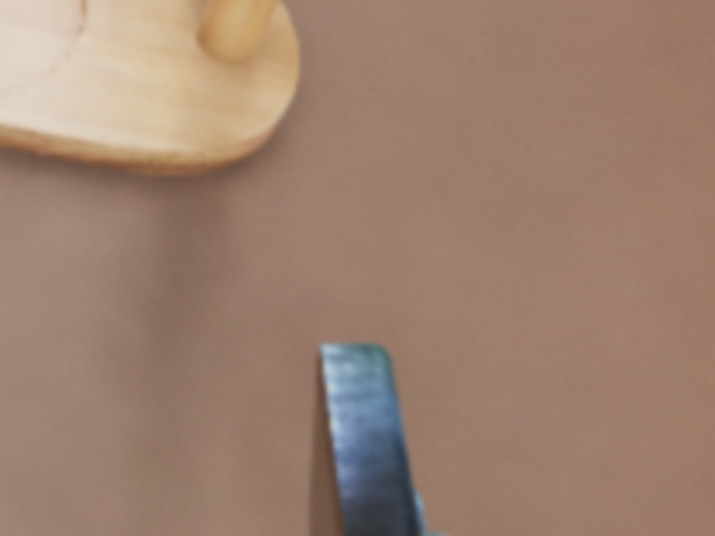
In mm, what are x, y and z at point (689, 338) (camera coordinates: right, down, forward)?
(134, 29, 659)

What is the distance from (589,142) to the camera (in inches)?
27.82

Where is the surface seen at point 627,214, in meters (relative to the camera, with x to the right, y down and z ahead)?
(0.114, -0.023, 0.689)

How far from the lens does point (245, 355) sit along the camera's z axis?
1.873ft

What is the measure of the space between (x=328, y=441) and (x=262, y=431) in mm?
420

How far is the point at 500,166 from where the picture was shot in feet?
2.222

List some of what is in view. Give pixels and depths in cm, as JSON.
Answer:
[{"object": "wooden rack", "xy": [180, 60], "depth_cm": 62.5}]

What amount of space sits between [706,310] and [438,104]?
0.141 metres

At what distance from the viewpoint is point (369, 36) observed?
69.5 cm

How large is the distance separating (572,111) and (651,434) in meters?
0.164

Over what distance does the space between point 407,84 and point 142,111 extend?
0.135 metres

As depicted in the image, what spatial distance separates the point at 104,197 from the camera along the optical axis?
0.589m

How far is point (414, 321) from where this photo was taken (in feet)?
2.001

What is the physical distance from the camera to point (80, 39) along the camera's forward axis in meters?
0.612

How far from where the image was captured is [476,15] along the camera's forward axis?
72.9 centimetres
